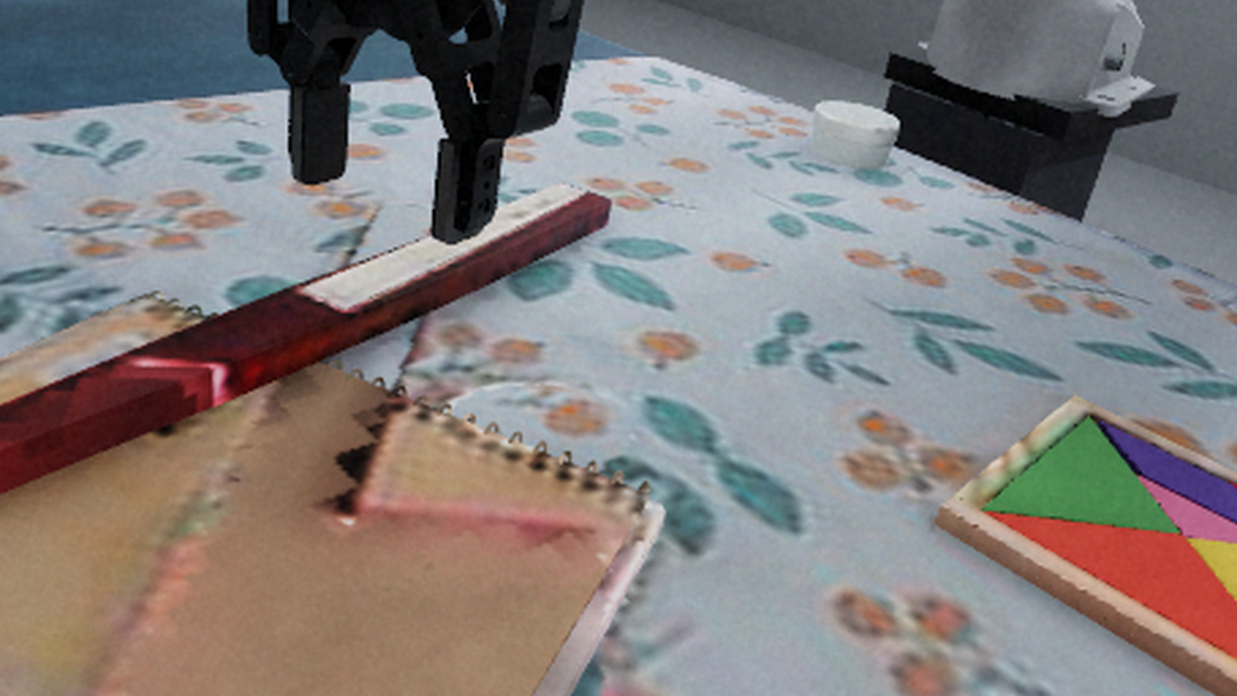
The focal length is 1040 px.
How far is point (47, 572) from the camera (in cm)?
25.9
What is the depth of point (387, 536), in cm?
28.8
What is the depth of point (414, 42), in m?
0.33
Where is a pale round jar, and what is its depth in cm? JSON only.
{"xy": [874, 140], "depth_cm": 66.7}
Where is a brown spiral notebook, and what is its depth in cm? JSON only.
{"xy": [346, 596], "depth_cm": 26.6}
